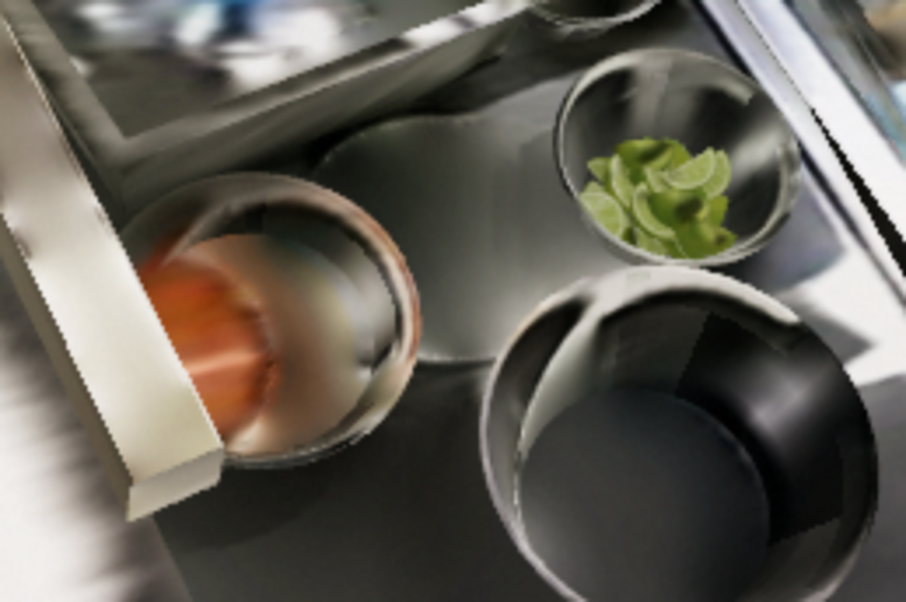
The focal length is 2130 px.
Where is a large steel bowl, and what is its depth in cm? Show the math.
Location: (760, 470)
Edges: (482, 455), (878, 455)
Size in pixels = 878 - 482 = 396 px
True size ≈ 28.5 cm
Distance = focal length * true size / size in pixels = 2130 * 28.5 / 396 = 153.3 cm
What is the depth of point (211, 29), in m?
1.674
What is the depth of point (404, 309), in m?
1.566
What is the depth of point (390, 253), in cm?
158.1
